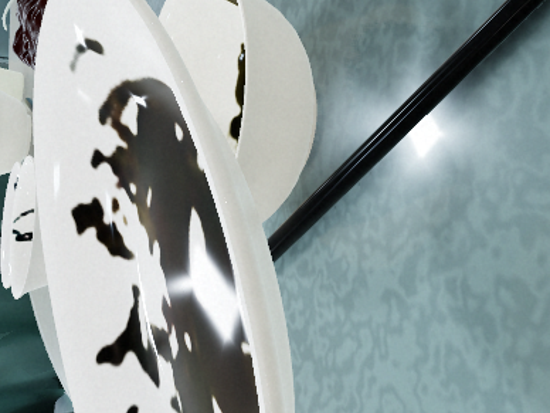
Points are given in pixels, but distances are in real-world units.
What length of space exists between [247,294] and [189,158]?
0.06m

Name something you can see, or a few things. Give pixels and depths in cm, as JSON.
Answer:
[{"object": "white plate", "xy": [135, 366], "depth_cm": 19.6}]

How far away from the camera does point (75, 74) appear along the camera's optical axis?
16.9cm

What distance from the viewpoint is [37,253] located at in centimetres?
54.5

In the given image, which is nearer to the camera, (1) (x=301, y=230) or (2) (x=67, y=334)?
(2) (x=67, y=334)

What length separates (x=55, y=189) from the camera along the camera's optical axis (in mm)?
200

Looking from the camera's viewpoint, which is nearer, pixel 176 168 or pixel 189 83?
pixel 189 83

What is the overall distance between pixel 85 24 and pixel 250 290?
3.33 inches

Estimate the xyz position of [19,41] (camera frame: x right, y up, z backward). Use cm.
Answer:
(-24.8, 16.0, -67.7)

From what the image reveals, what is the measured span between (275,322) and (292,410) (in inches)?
0.67

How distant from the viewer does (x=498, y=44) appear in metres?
0.18

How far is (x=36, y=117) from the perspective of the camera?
192mm

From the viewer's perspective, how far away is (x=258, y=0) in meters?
0.25

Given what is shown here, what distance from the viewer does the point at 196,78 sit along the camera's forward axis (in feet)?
1.04

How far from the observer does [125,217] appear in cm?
18.9

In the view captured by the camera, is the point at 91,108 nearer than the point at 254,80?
Yes

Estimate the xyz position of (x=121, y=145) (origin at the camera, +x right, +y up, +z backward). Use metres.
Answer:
(-0.039, 0.016, -0.178)

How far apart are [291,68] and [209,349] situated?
0.391ft
